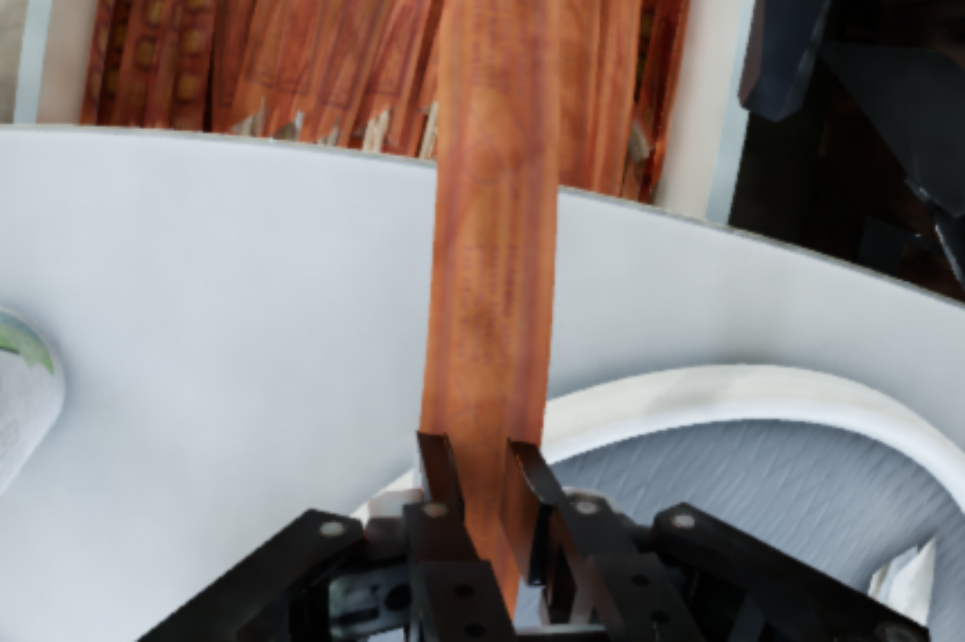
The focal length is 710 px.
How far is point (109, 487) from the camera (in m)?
0.285
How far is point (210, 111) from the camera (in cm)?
35.2
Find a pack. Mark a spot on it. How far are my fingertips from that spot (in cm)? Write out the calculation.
Where the fingertips would meet: at (468, 467), depth ≈ 17.5 cm
Pack: at (479, 136), depth ≈ 14.1 cm
Forward = object depth − fingertip depth = 14.1 − 17.5 = -3.4 cm
Right of the fingertips ≈ 0.0 cm
Down from the fingertips ≈ -7.1 cm
Distance = √(forward² + right² + down²) = √((-3.4)² + 0.0² + (-7.1)²) = 7.9 cm
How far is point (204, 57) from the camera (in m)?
0.336
